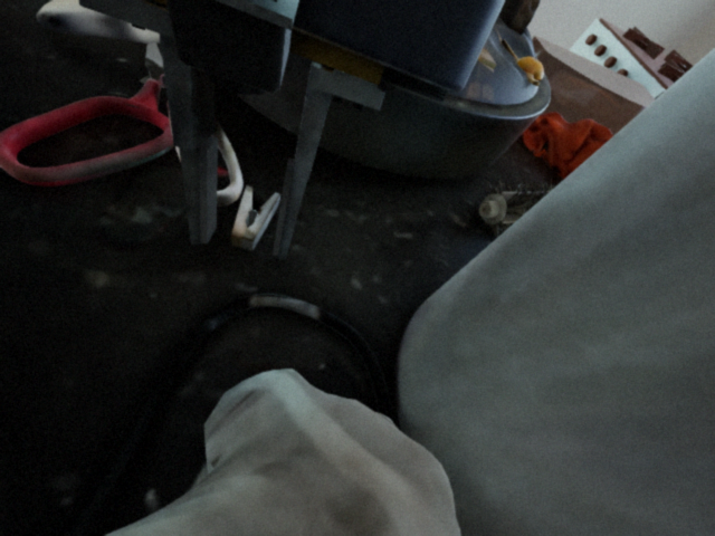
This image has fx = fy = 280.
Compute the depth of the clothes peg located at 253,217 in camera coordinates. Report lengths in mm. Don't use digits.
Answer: one hundred sixty-four millimetres
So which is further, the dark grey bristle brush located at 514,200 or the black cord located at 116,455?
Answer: the dark grey bristle brush
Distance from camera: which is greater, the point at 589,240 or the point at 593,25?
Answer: the point at 593,25
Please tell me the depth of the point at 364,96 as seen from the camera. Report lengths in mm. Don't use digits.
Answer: one hundred one millimetres
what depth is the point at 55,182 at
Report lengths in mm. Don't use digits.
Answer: one hundred forty-one millimetres
